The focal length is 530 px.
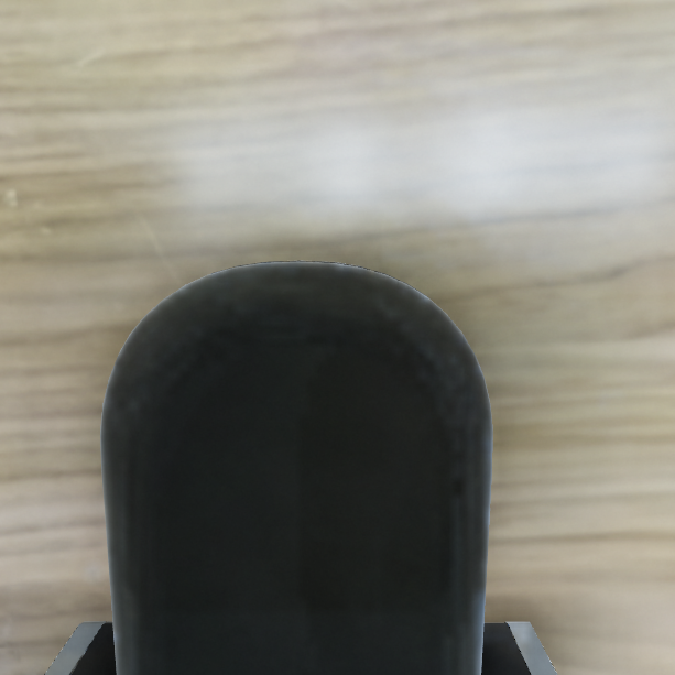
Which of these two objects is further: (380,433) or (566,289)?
(566,289)

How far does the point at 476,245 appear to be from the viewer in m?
0.12

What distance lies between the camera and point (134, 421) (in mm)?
76

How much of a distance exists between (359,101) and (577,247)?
6.1cm

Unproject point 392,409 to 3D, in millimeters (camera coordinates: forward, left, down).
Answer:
(75, -8, 10)

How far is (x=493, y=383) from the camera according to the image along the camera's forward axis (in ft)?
0.42

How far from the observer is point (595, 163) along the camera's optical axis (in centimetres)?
12.0

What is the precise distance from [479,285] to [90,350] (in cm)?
9.4

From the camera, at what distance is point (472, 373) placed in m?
0.08

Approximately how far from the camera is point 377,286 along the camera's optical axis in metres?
0.08

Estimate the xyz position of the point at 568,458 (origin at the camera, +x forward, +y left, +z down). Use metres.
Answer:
(0.131, -0.057, 0.030)

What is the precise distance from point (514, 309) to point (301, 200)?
5.7cm

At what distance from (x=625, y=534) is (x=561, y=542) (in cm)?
1.6

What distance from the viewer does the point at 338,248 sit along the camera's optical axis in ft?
0.40

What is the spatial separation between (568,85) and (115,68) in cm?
10.2

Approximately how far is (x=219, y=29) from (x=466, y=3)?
0.180 feet

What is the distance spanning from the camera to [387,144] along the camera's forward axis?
120 mm

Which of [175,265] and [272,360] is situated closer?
[272,360]

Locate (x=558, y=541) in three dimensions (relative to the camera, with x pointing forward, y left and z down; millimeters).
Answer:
(134, -56, 52)

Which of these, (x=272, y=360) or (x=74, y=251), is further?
(x=74, y=251)

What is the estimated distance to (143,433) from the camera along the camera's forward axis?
0.248ft
